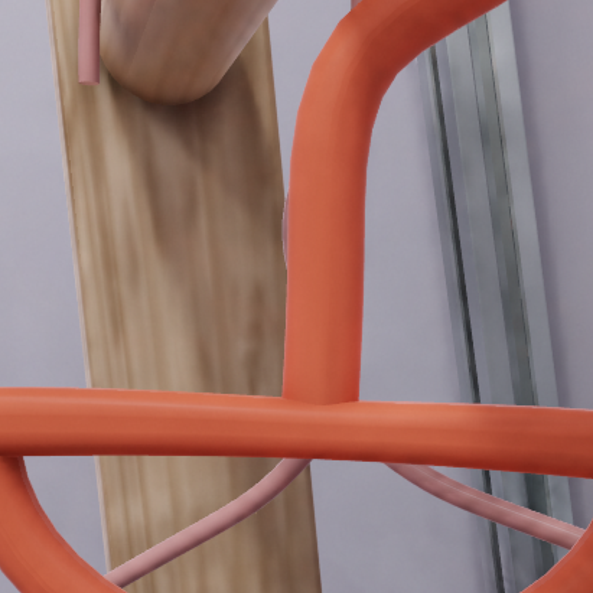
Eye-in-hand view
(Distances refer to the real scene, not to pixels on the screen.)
> Quick check: how far is point (533, 309) from point (452, 91)?
0.090 m
> From the camera, how far is point (385, 541)?
0.465 m
> Of point (511, 459) and point (533, 309), is the latter farther from the camera? (yes/no)
yes
> What's the distance from my viewpoint to point (452, 91)?
0.422 m
> More than 0.2 m between the camera and point (354, 437)? (yes/no)
no
> What distance is point (160, 452) from the camera at?
0.093 m
